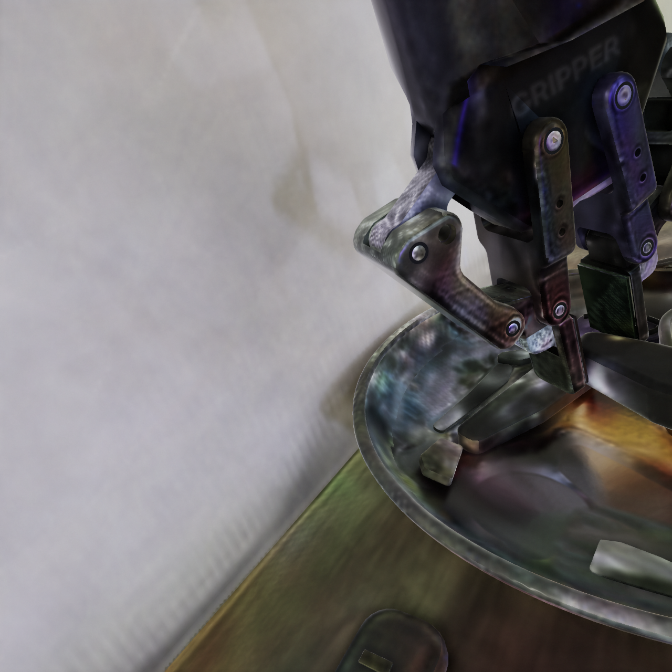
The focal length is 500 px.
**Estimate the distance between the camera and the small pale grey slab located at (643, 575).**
7.1 inches

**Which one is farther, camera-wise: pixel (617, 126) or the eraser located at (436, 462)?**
the eraser located at (436, 462)

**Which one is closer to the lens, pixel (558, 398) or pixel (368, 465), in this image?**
pixel (368, 465)

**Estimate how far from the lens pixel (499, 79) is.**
5.1 inches

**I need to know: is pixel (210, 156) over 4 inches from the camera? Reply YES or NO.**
YES

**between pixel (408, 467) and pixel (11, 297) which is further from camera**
pixel (408, 467)

